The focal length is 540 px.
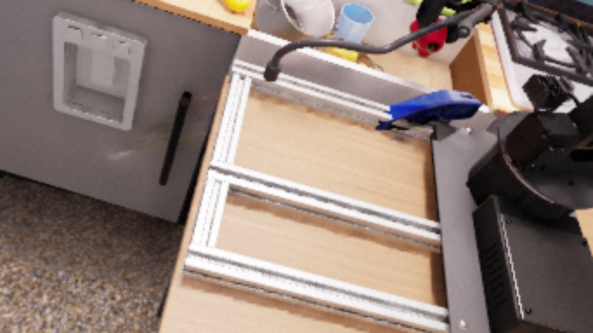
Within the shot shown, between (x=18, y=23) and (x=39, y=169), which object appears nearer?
(x=18, y=23)

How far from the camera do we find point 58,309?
89.1cm

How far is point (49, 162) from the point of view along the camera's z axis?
2.936 ft

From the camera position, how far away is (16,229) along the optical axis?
933 mm

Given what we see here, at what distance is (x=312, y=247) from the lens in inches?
19.21

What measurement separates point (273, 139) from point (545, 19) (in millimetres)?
531

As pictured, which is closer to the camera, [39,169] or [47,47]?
[47,47]

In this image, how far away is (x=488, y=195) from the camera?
1.728ft

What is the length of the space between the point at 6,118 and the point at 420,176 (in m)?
0.632

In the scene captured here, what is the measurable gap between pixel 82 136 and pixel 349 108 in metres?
0.466

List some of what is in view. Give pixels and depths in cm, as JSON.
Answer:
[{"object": "tall metal pot", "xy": [302, 14], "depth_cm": 77.6}, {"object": "grey door", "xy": [96, 106], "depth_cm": 77.4}, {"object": "knife", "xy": [233, 2], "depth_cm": 61.4}]

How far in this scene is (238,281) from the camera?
1.416ft

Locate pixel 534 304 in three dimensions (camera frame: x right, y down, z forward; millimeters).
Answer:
(183, 104, 447)

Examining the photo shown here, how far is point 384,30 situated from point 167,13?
0.339 metres

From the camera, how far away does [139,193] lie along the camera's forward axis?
0.942 m

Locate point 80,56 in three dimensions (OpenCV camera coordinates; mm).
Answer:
(-308, -157, 735)

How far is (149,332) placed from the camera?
922 millimetres
